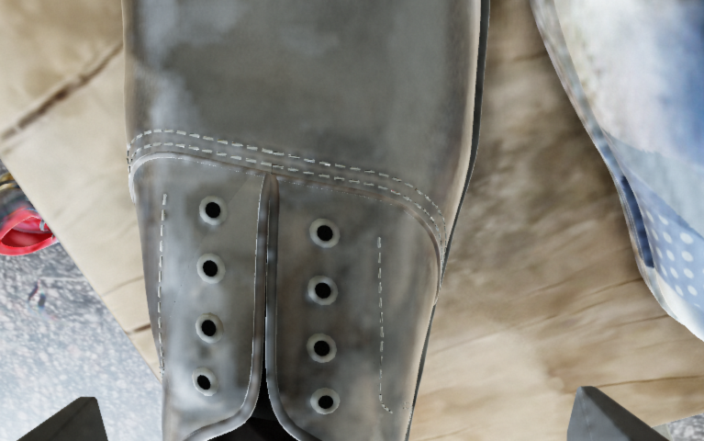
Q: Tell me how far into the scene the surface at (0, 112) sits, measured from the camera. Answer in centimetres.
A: 19.7 centimetres
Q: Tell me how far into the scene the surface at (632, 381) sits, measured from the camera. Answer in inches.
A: 10.0 inches
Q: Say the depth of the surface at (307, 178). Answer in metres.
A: 0.143 metres
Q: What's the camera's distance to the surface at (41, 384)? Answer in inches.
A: 37.4 inches
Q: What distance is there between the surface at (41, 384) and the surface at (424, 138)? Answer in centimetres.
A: 97.9 centimetres
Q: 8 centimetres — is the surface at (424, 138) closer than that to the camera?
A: no
